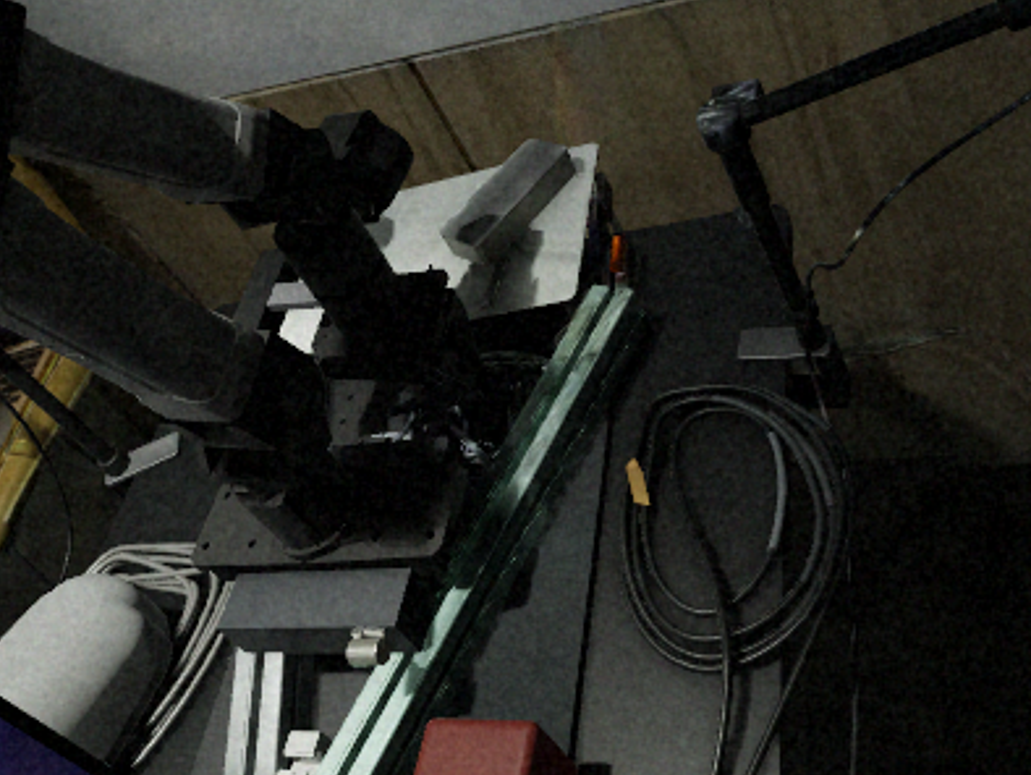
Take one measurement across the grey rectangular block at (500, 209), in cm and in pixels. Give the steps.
Real span ≈ 13.5 cm
Opposite edges: (455, 255), (565, 145)
Apparent span = √((565 − 455)² + (255 − 145)²) = 156 px
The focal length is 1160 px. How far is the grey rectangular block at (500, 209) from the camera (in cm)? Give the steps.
Depth = focal length × real span ÷ apparent span = 1160 × 13.5 ÷ 156 = 100.4 cm
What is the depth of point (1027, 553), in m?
1.606
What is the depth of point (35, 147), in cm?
58.6
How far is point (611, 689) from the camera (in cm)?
72.5
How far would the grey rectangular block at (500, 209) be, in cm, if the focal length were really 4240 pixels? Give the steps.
Depth = focal length × real span ÷ apparent span = 4240 × 13.5 ÷ 156 = 366.9 cm
